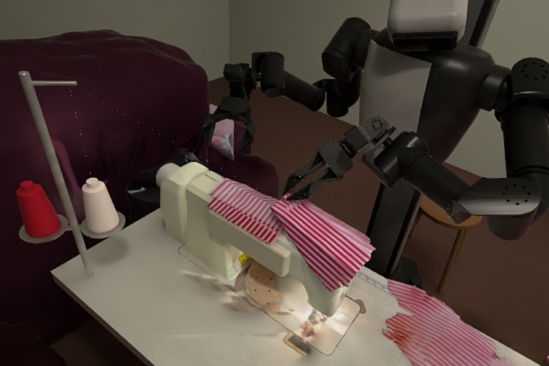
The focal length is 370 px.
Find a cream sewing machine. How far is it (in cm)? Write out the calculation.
Pixel: (306, 302)
Opposite edges: (162, 181), (342, 337)
Size in the image = √((342 - 162)² + (337 - 181)²) = 238 px
True size ≈ 60.9 cm
Depth = focal length · true size / size in the image = 370 · 60.9 / 238 = 94.7 cm
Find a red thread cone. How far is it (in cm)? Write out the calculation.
Pixel: (37, 225)
Opposite edges: (21, 183), (48, 236)
Size in the image = √((48 - 21)² + (236 - 183)²) = 59 px
True size ≈ 13.0 cm
Depth = focal length · true size / size in the image = 370 · 13.0 / 59 = 81.5 cm
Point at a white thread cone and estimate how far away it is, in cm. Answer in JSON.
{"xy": [98, 203], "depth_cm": 81.3}
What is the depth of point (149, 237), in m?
1.09
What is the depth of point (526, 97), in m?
0.78
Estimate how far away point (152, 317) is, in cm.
89.2
